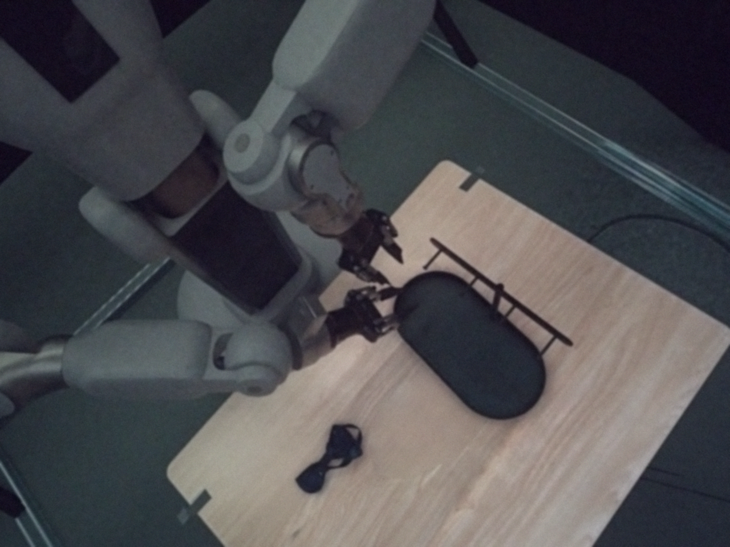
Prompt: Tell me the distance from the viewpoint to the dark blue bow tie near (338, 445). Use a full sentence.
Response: Measured from the camera, the dark blue bow tie near (338, 445) is 837 mm away.

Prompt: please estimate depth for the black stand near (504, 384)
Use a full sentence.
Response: The estimated depth of the black stand near (504, 384) from the camera is 839 mm.

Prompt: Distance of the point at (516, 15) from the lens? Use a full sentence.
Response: Relative to the camera, the point at (516, 15) sits at a depth of 1921 mm.

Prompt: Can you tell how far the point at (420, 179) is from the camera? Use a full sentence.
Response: The photo places the point at (420, 179) at a depth of 1755 mm.

